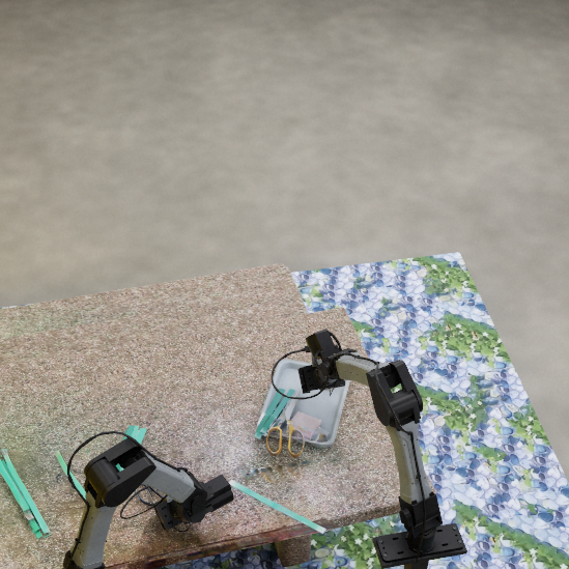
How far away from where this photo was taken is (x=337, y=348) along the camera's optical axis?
249.5 centimetres

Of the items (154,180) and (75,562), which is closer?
(75,562)

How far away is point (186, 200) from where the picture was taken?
4.274 meters

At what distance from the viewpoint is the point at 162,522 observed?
2.358m

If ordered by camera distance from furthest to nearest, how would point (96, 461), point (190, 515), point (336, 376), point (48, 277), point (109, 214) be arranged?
1. point (109, 214)
2. point (48, 277)
3. point (336, 376)
4. point (190, 515)
5. point (96, 461)

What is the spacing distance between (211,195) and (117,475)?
240.2 cm

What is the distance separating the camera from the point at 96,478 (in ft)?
6.647

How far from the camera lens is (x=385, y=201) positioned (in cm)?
428.7

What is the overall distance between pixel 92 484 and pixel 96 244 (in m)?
2.138

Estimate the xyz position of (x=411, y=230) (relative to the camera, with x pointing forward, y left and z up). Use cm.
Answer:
(415.0, -52.9, 22.4)

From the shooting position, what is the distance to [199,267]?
3967mm

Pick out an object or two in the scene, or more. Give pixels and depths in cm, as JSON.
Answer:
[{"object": "green strips", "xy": [35, 513], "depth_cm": 243.4}, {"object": "teal green strip", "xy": [289, 512], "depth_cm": 245.3}]

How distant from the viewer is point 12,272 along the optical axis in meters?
3.935

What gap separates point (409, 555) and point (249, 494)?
0.426m

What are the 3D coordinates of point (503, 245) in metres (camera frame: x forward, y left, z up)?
(4.091, -0.895, 0.161)

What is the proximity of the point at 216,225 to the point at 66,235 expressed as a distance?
0.614 m

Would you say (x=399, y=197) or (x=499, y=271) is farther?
(x=399, y=197)

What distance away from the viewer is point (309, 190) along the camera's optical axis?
170.75 inches
